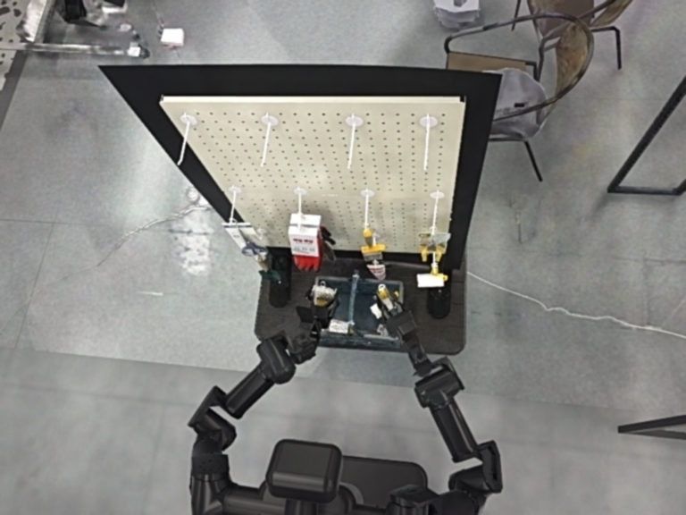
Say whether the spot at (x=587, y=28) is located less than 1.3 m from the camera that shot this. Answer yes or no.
no
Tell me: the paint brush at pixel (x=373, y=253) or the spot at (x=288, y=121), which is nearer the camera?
the spot at (x=288, y=121)
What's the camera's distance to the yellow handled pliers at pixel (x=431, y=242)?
about 1.4 m
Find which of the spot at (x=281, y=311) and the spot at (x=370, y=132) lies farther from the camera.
the spot at (x=281, y=311)
